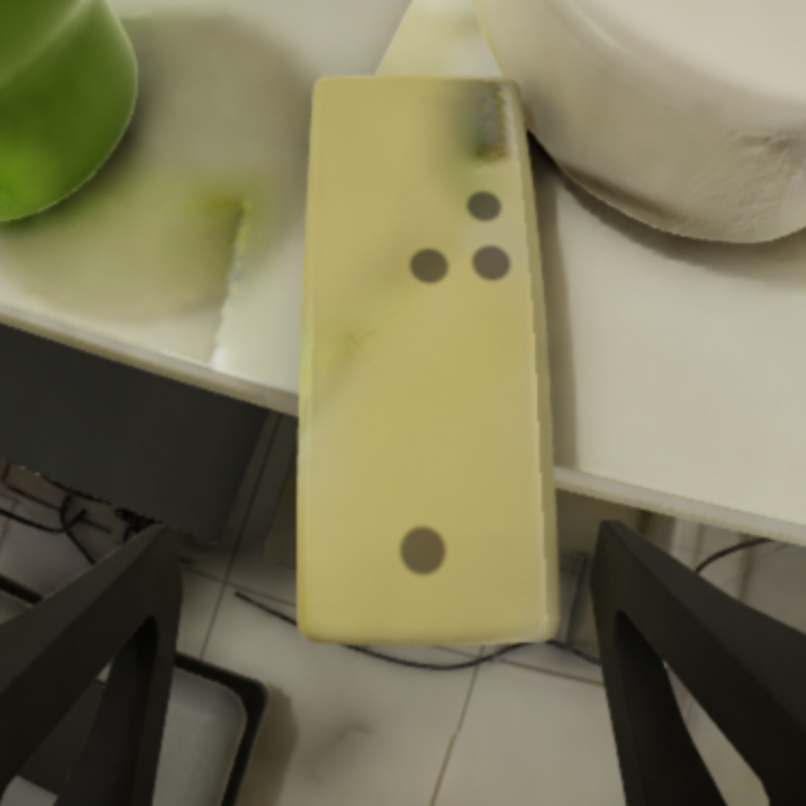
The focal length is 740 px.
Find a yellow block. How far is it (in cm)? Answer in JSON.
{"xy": [458, 248], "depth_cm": 13.1}
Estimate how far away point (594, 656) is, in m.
0.871
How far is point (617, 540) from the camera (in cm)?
10.1
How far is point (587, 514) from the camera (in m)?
0.910
